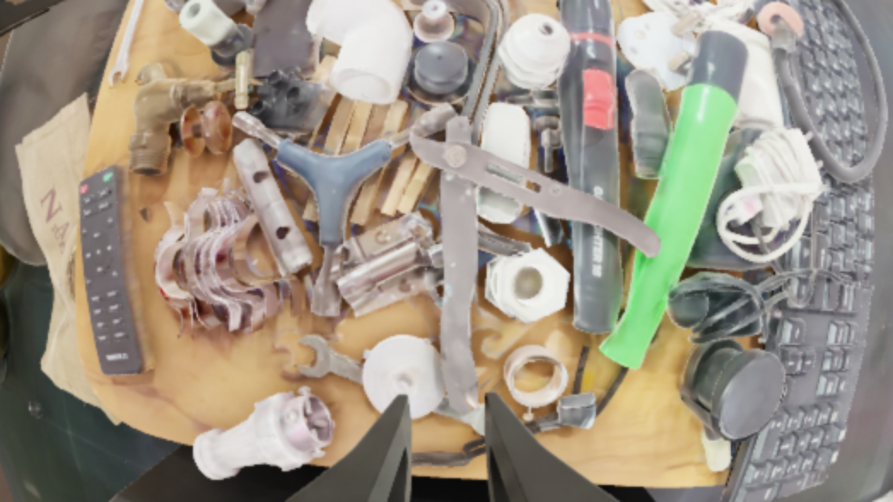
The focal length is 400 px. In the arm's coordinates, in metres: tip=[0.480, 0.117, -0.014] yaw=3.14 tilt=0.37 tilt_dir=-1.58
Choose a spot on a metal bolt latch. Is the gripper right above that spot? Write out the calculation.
Metal bolt latch: pixel (366, 286)
Where the gripper would land: (447, 346)
Offset right in the image: about -0.037 m
Offset up in the image: about 0.029 m
Image right, in the arm's axes = (cos(yaw), sin(yaw)) = (cos(3.14), sin(3.14)) = (-1.000, 0.002)
Image up, in the arm's axes = (-sin(yaw), cos(yaw)) = (-0.002, -1.000)
Move = offset right * image right + offset up * image up = -0.037 * (-1.000, 0.002) + 0.029 * (-0.002, -1.000) = (0.037, -0.029) m
New position = tip + move = (0.480, 0.117) + (0.037, -0.029) = (0.517, 0.088) m
Distance to move = sqrt(0.037^2 + (-0.029)^2) = 0.047 m
Lined up (within 0.02 m)? 0.047 >= 0.02, so no
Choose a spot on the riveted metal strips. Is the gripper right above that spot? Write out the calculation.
Riveted metal strips: pixel (455, 222)
Where the gripper would land: (447, 346)
Offset right in the image: about 0.006 m
Offset up in the image: about 0.056 m
Image right, in the arm's axes = (cos(yaw), sin(yaw)) = (cos(3.14), sin(3.14)) = (-1.000, 0.002)
Image up, in the arm's axes = (-sin(yaw), cos(yaw)) = (-0.002, -1.000)
Move = offset right * image right + offset up * image up = 0.006 * (-1.000, 0.002) + 0.056 * (-0.002, -1.000) = (-0.006, -0.056) m
New position = tip + move = (0.480, 0.117) + (-0.006, -0.056) = (0.474, 0.061) m
Distance to move = sqrt((-0.006)^2 + (-0.056)^2) = 0.056 m
Lined up (within 0.02 m)? 0.056 >= 0.02, so no
